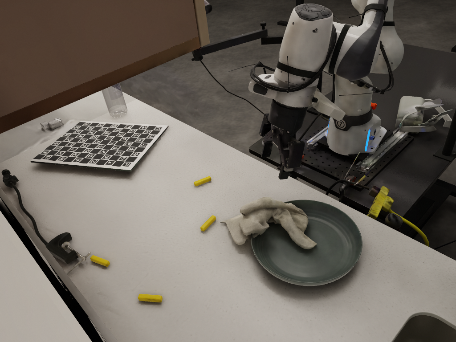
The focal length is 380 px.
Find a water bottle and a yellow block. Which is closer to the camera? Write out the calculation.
Water bottle: pixel (111, 95), depth ≈ 141.3 cm
Yellow block: pixel (152, 299), depth ≈ 80.5 cm
Compare the depths: 80.5 < 141.3
Answer: yellow block
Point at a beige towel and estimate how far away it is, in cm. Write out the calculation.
Position in the image: (240, 231)
Edge pixels: (228, 219), (307, 224)
Apparent size = √((307 − 228)² + (224 − 219)²) = 79 px
Actual size ≈ 20.2 cm
Depth = focal length × actual size / apparent size = 380 × 20.2 / 79 = 97.2 cm
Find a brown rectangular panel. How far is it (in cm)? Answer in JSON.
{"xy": [200, 10], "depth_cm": 56.0}
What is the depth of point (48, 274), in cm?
200.7
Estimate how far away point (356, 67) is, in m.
0.728
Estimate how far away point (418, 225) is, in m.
1.834
